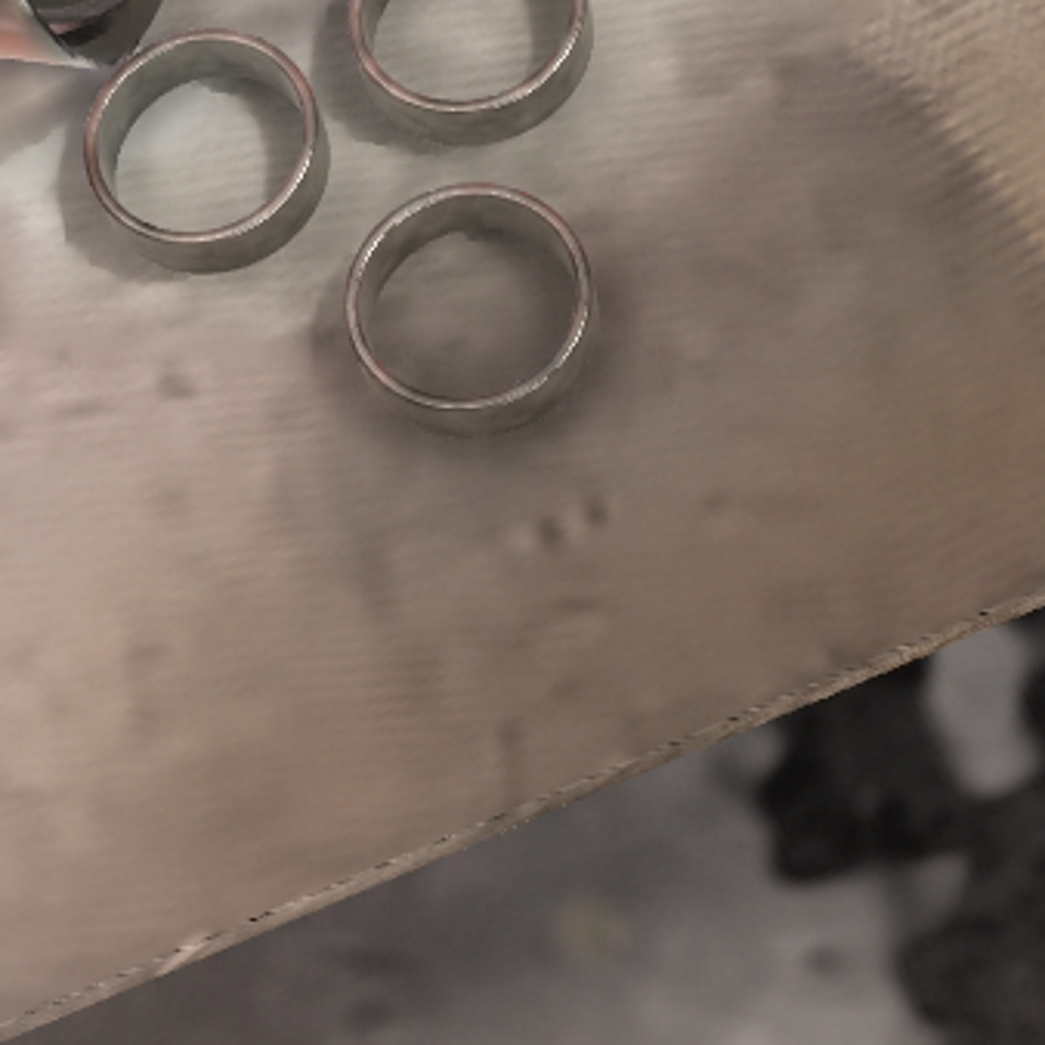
Question: Does the loose metal ring at (x=174, y=255) measure less than 6 cm from side to side?
Answer: Yes.

Question: Not the pixel distance, the real one: how far is the silver metal ring at (x=440, y=221) from the loose metal ring at (x=174, y=255)? Use centimeters.
Answer: 4.2 cm.

Question: Would you say the silver metal ring at (x=440, y=221) is wider than 5 cm?
Answer: No.

Question: Estimate how far from the lens the silver metal ring at (x=440, y=221) is. Use centimeters.
Answer: 46.5 cm.

Question: please estimate depth for the loose metal ring at (x=174, y=255)
Use centimeters.
Answer: 47.1 cm.

